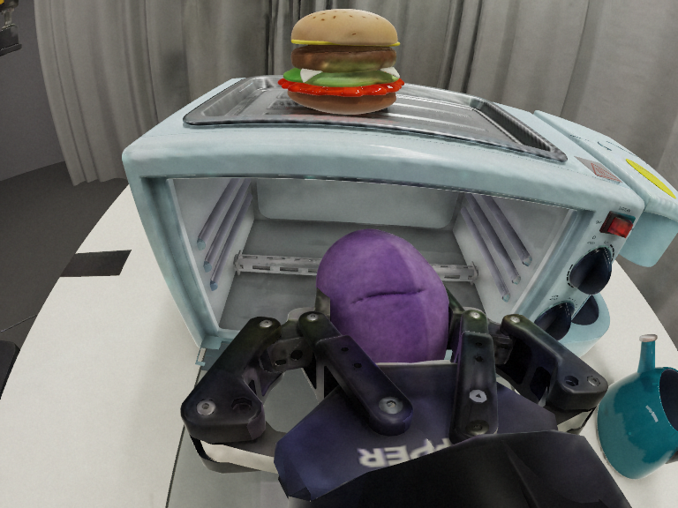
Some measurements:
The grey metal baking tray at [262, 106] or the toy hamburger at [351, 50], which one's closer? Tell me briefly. I'd say the toy hamburger.
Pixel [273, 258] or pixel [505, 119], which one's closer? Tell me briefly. I'd say pixel [505, 119].
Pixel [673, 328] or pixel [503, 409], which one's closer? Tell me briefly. I'd say pixel [503, 409].
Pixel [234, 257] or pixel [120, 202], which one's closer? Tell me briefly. I'd say pixel [234, 257].
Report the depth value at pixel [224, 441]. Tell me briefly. Looks like 6.9 cm.
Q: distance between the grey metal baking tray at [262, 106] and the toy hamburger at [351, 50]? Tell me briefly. 7.7 cm
